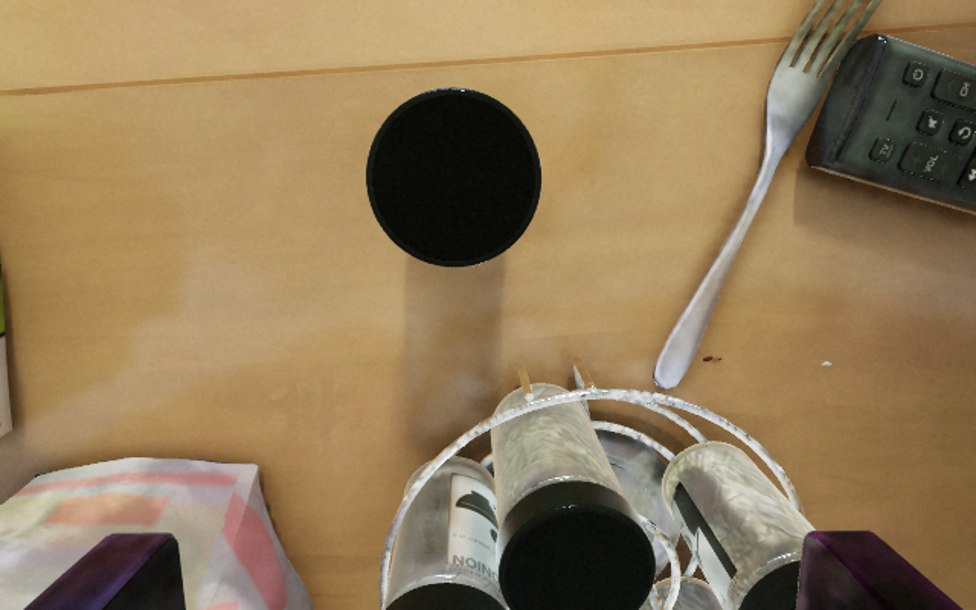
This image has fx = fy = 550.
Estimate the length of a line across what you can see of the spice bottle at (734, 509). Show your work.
Real size: about 4.0 cm
Opposite edges: (689, 546), (770, 481)
Size in pixels = sqrt((770 - 689)^2 + (546 - 481)^2) = 104 px
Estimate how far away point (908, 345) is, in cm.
25.4
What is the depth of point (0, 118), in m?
0.219
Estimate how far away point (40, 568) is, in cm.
19.8
